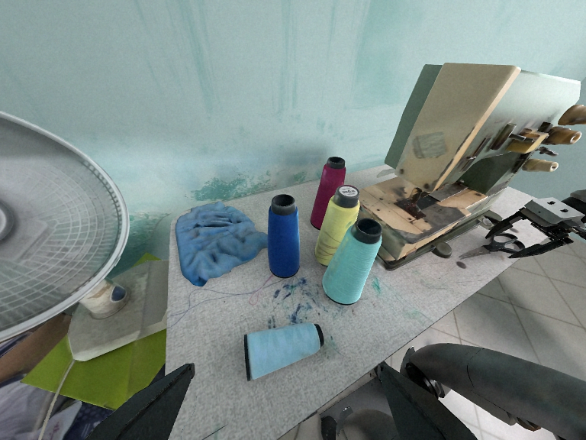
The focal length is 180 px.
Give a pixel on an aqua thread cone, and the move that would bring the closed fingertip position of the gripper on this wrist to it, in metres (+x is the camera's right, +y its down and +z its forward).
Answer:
[352, 279], offset (0.090, 0.025, 0.185)

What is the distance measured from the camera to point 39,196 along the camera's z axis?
0.964 ft

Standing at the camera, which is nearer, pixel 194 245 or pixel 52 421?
pixel 194 245

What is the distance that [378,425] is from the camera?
31.9 centimetres

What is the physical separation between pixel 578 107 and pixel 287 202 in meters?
0.49

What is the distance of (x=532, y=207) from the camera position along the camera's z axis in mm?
324

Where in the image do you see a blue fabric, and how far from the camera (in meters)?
[207,250], 0.368 meters

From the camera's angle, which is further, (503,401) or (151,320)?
(151,320)

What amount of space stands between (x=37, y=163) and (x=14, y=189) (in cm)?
5.0

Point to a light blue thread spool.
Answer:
(262, 357)

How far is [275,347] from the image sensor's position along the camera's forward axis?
0.23 meters

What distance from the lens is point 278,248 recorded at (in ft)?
0.96

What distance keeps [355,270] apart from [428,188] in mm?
190

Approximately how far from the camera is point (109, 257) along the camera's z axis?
0.34 metres

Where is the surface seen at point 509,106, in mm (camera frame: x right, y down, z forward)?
(281, -147, 228)

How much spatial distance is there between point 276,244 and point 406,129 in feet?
1.00

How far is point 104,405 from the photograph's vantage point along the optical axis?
0.35 meters

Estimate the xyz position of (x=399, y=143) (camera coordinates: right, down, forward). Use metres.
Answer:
(0.201, -0.144, 0.332)

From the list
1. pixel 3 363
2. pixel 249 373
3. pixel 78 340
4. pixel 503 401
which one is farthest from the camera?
pixel 3 363

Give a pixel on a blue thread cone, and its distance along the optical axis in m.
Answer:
(286, 265), 0.318 m

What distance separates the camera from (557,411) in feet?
0.81
